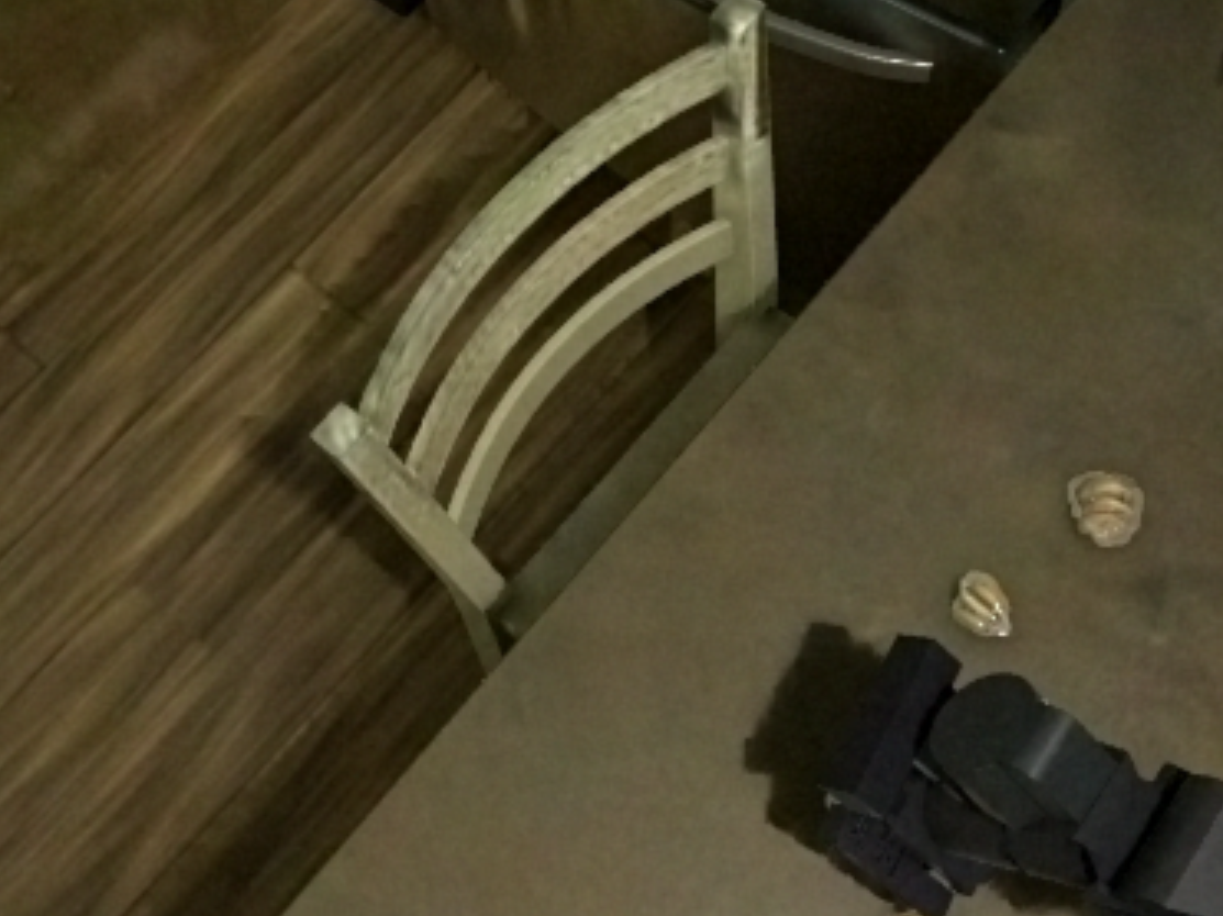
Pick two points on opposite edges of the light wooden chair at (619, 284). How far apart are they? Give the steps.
Physical span ≈ 43.4 cm
Edges: (402, 536), (771, 111)
Span in the image = sqrt((771 - 402)^2 + (536 - 111)^2) = 563 px
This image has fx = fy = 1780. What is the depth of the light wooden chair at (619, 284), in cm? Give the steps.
Depth = focal length * physical span / span in the image = 1780 * 43.4 / 563 = 137.2 cm
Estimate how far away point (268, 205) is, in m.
2.42
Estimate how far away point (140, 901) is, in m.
2.09
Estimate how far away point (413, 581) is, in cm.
218.3
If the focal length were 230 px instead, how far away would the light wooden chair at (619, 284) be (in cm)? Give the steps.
Depth = focal length * physical span / span in the image = 230 * 43.4 / 563 = 17.7 cm
